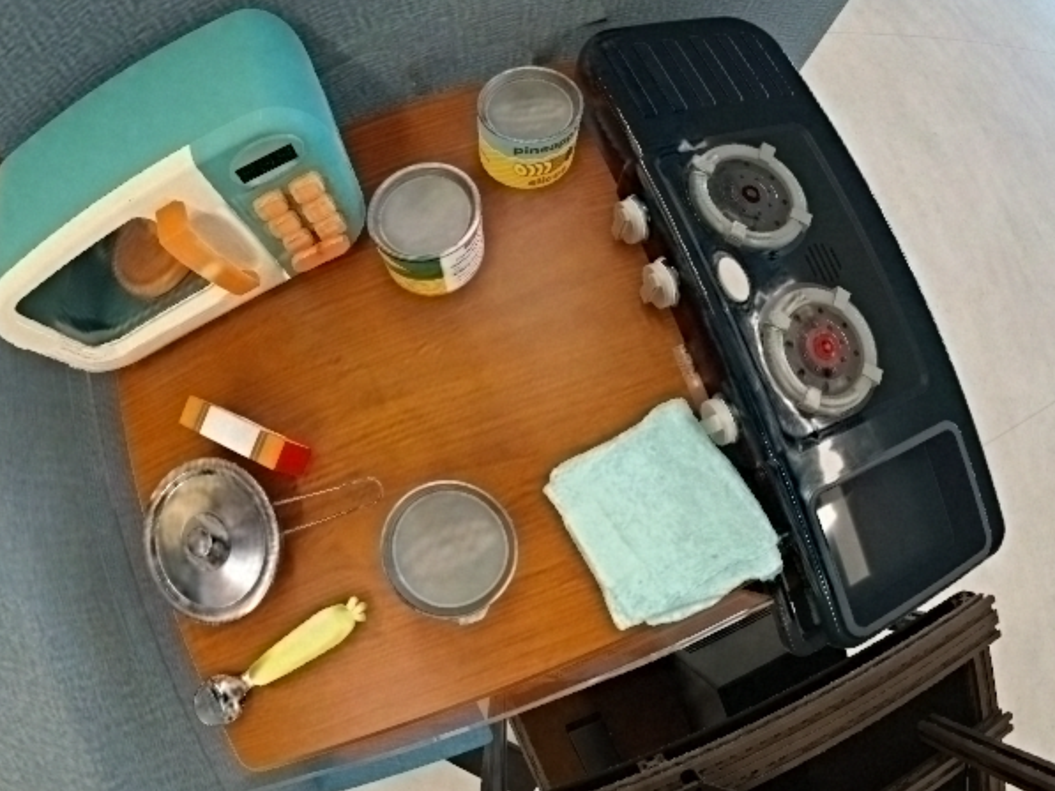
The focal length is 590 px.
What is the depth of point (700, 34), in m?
0.353
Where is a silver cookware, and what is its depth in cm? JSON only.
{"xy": [211, 512], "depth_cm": 29.8}
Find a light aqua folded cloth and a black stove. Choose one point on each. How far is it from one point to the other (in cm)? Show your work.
Light aqua folded cloth: at (640, 482), depth ≈ 35.6 cm
Black stove: at (815, 322), depth ≈ 34.3 cm
Difference across the image ≈ 15.0 cm
Depth difference = 35.6 − 34.3 = 1.3 cm
Distance = √(difference across the image² + depth difference²) = √(15.0² + 1.3²) = 15.1 cm
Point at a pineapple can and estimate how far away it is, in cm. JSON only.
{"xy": [532, 149], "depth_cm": 32.2}
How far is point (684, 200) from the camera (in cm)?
34.0
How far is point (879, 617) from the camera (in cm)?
33.6
